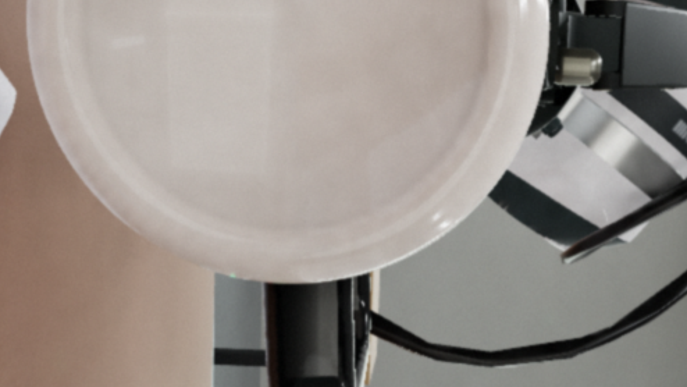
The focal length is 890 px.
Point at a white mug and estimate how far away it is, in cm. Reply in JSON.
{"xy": [323, 22], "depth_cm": 14.1}
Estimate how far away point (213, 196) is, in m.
0.144
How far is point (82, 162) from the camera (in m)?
0.142
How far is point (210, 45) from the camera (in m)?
0.141
